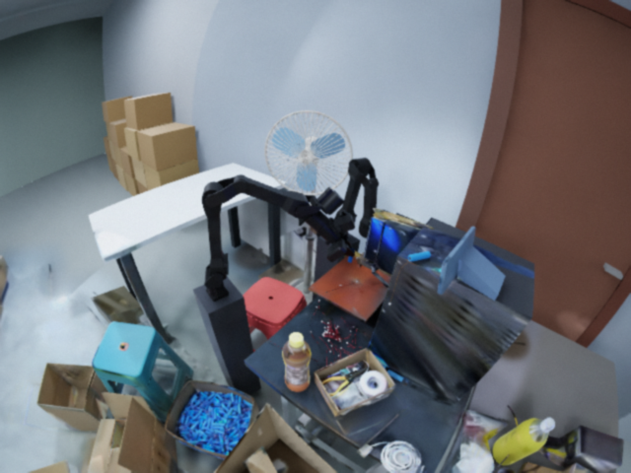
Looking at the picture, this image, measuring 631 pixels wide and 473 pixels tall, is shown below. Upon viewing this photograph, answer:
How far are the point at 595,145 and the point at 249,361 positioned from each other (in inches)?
56.81

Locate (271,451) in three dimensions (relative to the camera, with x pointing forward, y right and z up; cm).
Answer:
(88.7, -18.2, -89.5)

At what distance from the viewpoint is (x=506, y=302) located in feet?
1.403

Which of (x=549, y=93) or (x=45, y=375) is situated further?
(x=45, y=375)

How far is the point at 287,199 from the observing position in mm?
761

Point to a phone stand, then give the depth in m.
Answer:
[478,268], 0.462 m

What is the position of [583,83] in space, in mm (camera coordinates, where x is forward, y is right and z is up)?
(556, 1001, 573)

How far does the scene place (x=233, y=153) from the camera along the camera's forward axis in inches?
81.07

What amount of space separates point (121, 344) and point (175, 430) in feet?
1.458

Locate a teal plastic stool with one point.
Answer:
[139,353]

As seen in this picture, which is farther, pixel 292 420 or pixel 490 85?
pixel 292 420

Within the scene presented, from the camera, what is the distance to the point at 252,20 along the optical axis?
1386 mm

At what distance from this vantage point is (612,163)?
584 millimetres

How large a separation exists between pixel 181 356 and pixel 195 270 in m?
0.814

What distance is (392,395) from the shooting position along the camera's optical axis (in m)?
0.628

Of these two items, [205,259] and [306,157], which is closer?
[306,157]

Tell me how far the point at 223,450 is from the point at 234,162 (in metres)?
1.959

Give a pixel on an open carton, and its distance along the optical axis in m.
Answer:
[61,390], 0.889 m

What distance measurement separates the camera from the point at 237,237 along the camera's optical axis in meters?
2.336

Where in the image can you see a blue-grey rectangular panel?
[446, 270]

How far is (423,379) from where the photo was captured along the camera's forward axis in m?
0.631
